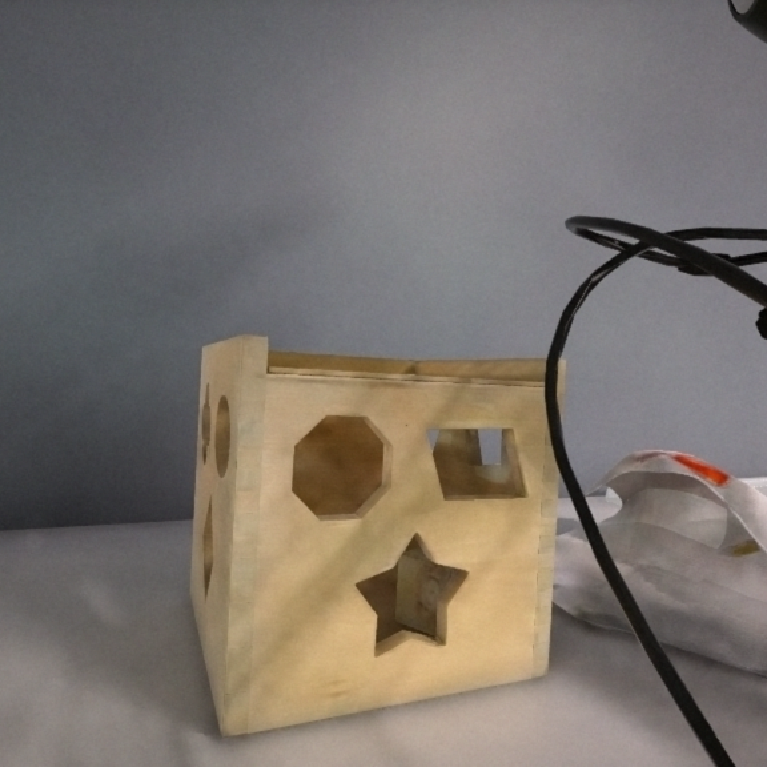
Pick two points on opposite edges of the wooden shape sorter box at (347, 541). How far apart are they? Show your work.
Actual size: about 17.2 cm
Edges: (193, 533), (555, 552)
Apparent size = sqrt((555 - 193)^2 + (552 - 533)^2) = 362 px
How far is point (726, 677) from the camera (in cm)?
26.6
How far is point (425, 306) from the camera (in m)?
0.581
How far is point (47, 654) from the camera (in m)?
0.256
